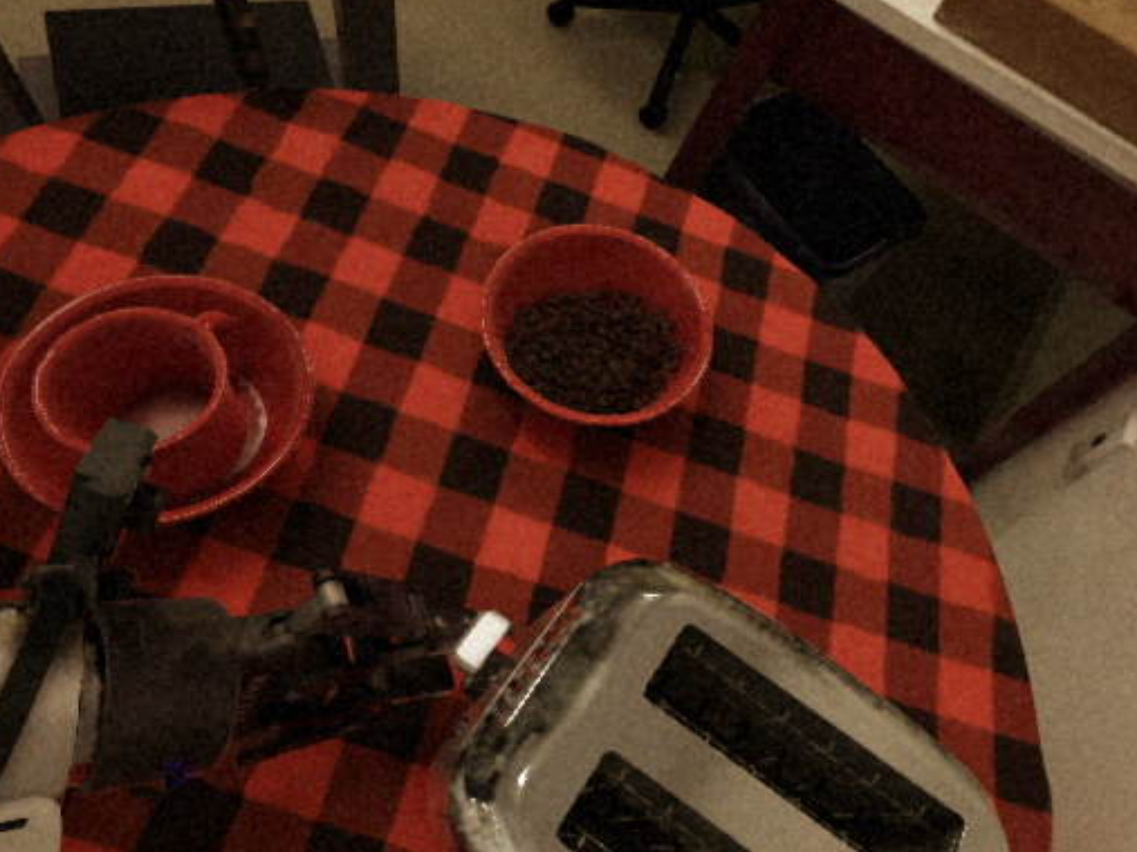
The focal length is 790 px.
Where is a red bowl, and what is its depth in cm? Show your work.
Position in the image: (514, 272)
Edge pixels: (480, 325), (713, 325)
Span in the image = 713 − 480 = 233 px
True span ≈ 16.2 cm
Distance = focal length × true span ÷ span in the image = 790 × 16.2 ÷ 233 = 54.9 cm
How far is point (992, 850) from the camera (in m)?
0.313
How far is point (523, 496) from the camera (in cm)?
53.2
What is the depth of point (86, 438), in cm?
44.7
